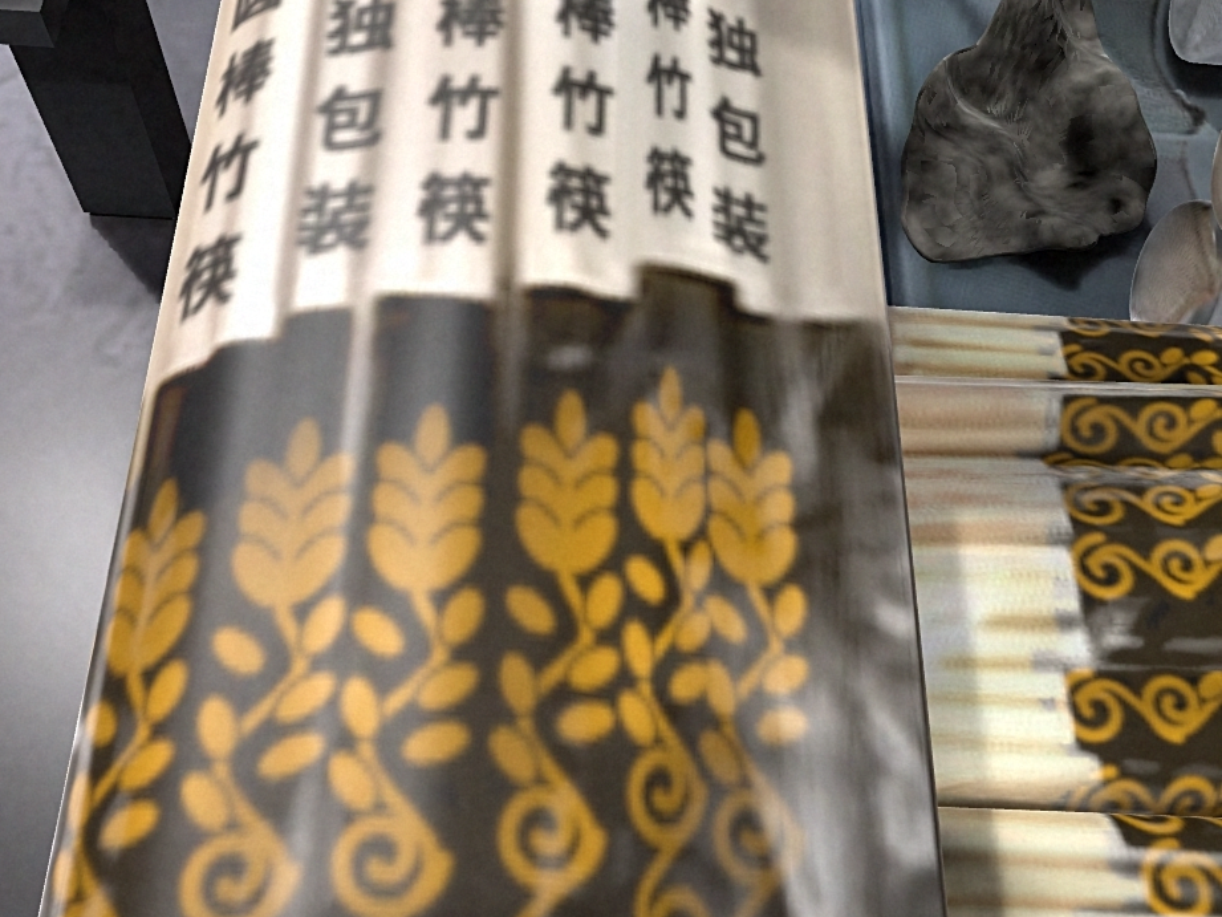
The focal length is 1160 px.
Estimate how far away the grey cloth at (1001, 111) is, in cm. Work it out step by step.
Actual size ~ 6.2 cm
Opposite edges: (905, 142), (1123, 73)
Size in pixels = sqrt((1123 - 905)**2 + (142 - 73)**2) = 229 px
Distance from the camera = focal length * actual size / size in pixels = 1160 * 6.2 / 229 = 31.4 cm
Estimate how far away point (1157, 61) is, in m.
0.34
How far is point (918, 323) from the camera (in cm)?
21.8
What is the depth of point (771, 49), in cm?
13.5
